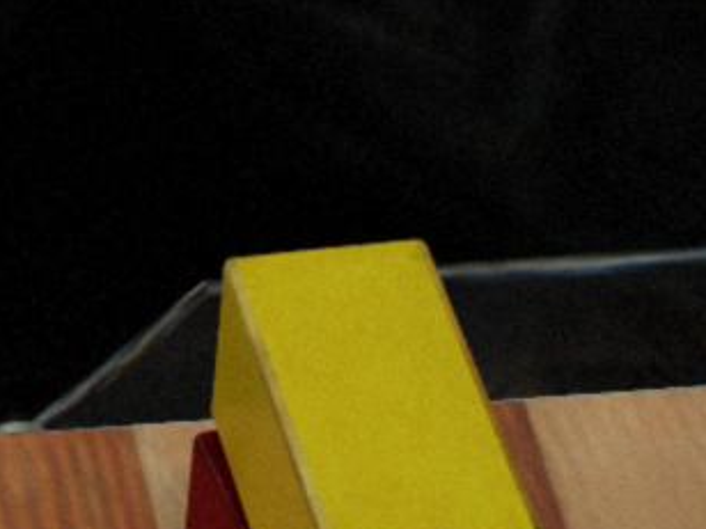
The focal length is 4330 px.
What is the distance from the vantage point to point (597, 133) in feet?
2.673

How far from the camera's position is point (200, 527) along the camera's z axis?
60.6 cm

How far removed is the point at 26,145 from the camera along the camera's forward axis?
2.556 feet

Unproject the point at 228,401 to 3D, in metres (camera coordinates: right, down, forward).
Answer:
(-0.017, 0.019, 0.592)

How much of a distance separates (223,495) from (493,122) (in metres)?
0.227

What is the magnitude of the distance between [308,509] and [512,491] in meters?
0.027

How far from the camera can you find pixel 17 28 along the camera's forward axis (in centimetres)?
76.0

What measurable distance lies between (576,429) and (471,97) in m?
0.160

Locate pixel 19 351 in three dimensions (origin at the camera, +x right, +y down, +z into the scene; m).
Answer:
(-0.062, 0.016, 0.809)

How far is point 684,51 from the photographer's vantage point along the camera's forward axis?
2.646 feet

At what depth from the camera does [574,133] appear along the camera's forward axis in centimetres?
81.5

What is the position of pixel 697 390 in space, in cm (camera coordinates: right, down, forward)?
(5.3, 1.9, 66.4)

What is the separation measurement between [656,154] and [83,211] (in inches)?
4.36

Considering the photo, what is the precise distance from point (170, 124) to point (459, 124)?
5.5 centimetres

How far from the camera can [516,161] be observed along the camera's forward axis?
812 mm

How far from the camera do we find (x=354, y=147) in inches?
31.23

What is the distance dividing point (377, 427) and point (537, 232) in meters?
0.255

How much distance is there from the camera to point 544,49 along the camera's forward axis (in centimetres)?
80.2
